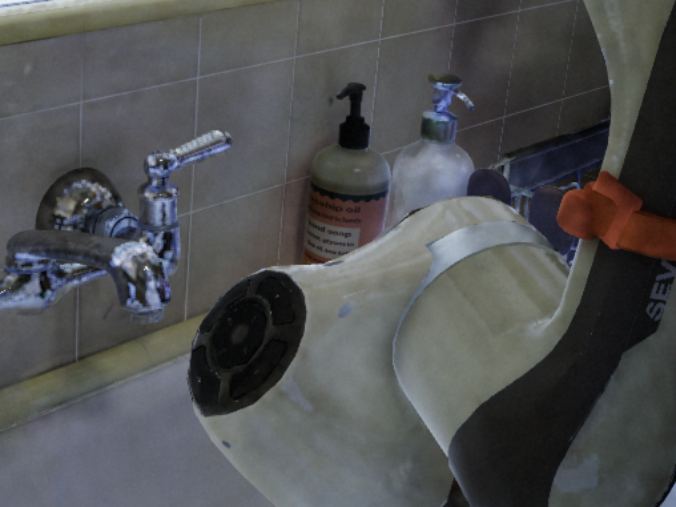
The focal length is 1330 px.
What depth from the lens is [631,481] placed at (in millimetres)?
526

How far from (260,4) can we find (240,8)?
22mm

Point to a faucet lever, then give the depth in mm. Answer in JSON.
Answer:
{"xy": [153, 167], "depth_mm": 863}

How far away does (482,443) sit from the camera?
527 mm

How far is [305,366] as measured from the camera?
1.834 ft

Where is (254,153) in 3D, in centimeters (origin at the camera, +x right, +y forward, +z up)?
(-6.8, 108.0, 8.1)

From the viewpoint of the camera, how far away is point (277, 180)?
1.113 metres

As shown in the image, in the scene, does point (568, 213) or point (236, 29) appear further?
point (236, 29)

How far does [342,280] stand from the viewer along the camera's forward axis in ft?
1.915

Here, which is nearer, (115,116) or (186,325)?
(115,116)

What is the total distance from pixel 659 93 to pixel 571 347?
103 millimetres

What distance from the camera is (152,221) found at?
0.875 m

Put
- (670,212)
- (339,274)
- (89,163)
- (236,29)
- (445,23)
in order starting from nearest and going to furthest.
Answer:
(670,212) → (339,274) → (89,163) → (236,29) → (445,23)

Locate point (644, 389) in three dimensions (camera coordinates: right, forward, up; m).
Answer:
(0.119, 0.516, -0.053)

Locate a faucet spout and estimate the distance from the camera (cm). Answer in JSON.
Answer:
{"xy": [119, 258], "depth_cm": 69.3}

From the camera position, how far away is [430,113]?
3.559 ft

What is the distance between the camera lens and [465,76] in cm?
127.3

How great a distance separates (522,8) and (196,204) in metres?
0.443

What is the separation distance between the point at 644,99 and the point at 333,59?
0.654m
